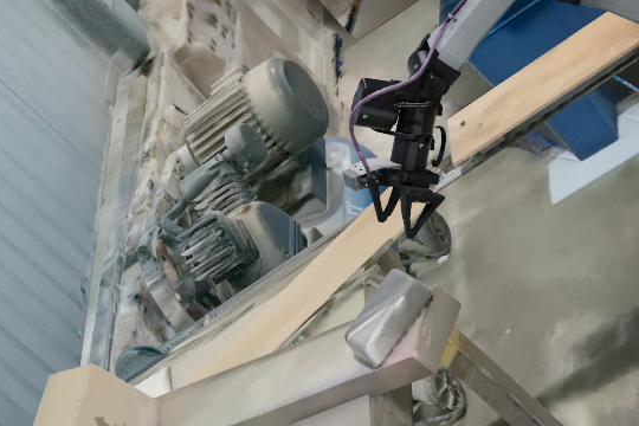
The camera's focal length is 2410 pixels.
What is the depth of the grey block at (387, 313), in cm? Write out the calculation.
Physical size: about 15.0 cm
Endpoints: (357, 354), (414, 278)
Apparent size = sqrt((414 - 357)^2 + (354 - 278)^2) = 95 px
Depth = focal length * physical size / apparent size = 2410 * 15.0 / 95 = 380.5 cm
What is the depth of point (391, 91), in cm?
365.9
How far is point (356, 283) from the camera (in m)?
4.040
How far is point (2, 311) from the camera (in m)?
4.938
